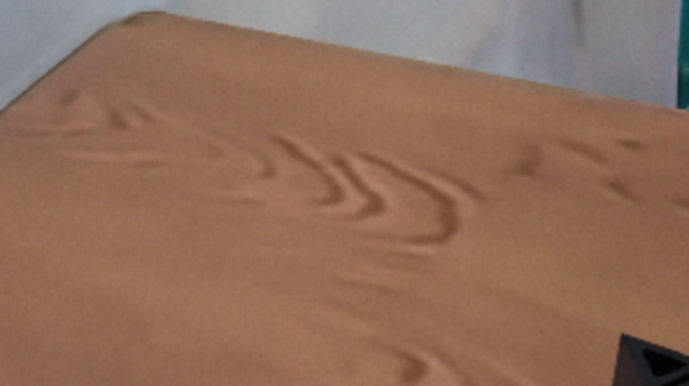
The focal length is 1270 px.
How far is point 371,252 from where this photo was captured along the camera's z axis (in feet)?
1.663

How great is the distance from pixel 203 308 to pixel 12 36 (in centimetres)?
22.7

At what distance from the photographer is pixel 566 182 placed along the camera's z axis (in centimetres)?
51.7

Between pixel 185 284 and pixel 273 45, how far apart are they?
6.79 inches

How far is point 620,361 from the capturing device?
149 millimetres

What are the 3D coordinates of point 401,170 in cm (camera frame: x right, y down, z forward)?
(2.4, -0.9, 54.3)

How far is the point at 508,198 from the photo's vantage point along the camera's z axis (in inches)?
20.31

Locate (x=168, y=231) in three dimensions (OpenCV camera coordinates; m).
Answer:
(-0.075, 0.016, 0.542)

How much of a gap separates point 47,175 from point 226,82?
0.324ft

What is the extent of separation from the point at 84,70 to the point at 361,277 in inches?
9.31

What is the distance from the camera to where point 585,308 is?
46.2 cm

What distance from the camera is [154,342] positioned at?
1.607ft

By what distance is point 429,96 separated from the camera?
22.87 inches

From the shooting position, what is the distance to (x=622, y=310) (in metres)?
0.458

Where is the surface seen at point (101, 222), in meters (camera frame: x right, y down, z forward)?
(-0.107, 0.013, 0.556)

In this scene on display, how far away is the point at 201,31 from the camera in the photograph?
2.186ft
